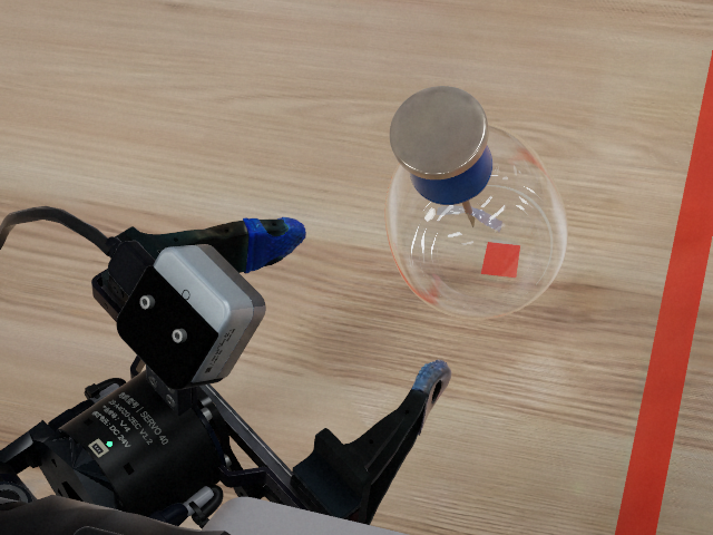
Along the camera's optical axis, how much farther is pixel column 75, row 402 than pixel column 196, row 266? around 31.4 centimetres
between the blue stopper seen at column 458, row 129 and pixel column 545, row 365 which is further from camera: pixel column 545, row 365
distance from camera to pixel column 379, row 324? around 87.6 centimetres
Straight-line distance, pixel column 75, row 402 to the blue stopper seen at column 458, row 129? around 30.6 centimetres
